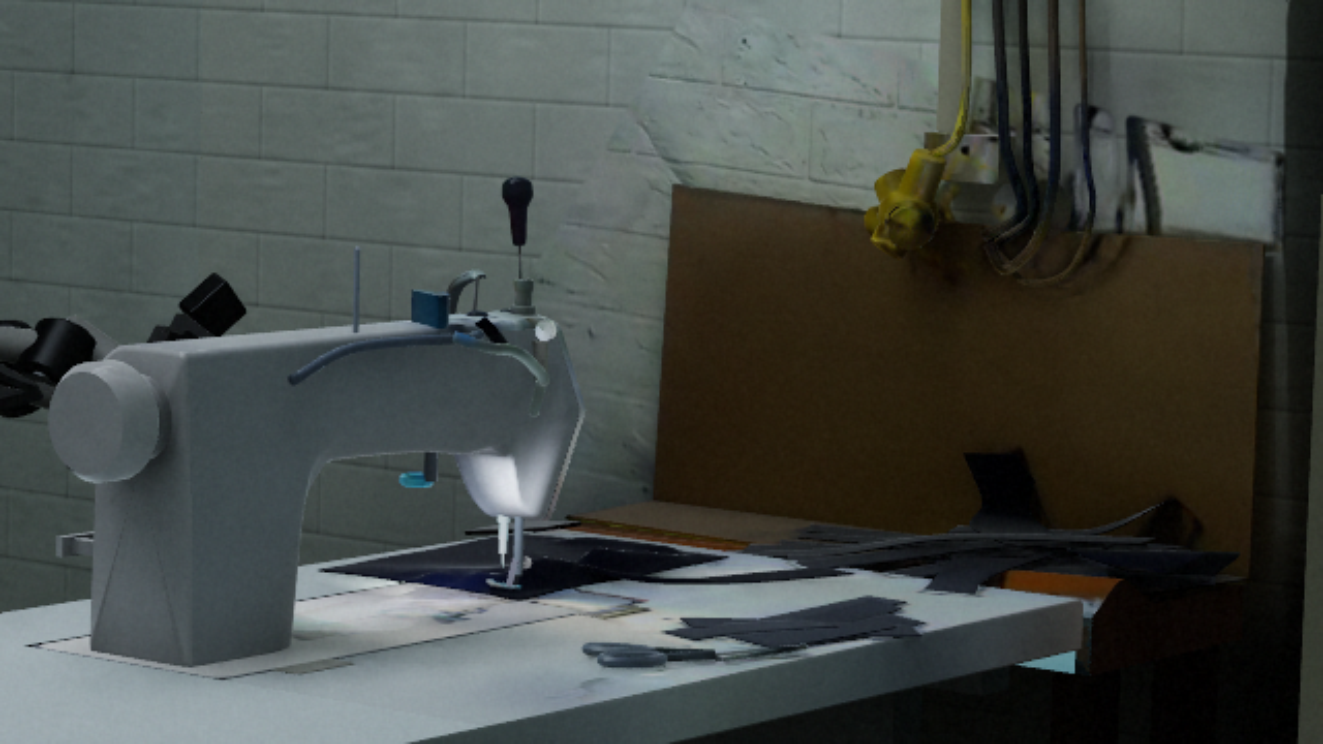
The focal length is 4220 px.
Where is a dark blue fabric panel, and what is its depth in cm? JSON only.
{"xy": [447, 567], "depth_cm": 332.8}
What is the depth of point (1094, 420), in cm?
354.7
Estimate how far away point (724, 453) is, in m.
3.776
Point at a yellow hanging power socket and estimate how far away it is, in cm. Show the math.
Pixel: (906, 222)
Endpoints: (889, 256), (923, 149)
Size in the image = √((923 − 889)² + (256 − 149)²) = 112 px
Actual size ≈ 9.6 cm
Distance from the camera = focal length × actual size ÷ size in the image = 4220 × 9.6 ÷ 112 = 361.7 cm
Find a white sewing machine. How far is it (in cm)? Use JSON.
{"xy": [441, 385], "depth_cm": 309.1}
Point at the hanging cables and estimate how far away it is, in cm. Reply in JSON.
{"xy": [995, 257], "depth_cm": 357.1}
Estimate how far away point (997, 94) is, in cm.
357.2
